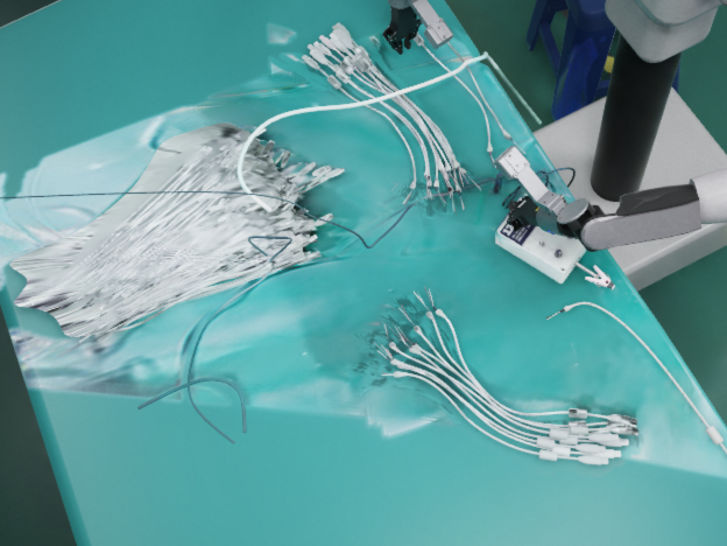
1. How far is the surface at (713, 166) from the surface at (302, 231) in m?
1.15
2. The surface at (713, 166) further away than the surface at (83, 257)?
yes
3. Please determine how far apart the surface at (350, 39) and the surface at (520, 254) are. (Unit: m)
0.66
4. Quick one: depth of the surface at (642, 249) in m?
2.27
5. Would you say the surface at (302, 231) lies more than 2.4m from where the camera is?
no
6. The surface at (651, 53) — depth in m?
1.71
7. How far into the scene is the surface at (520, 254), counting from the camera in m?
1.78
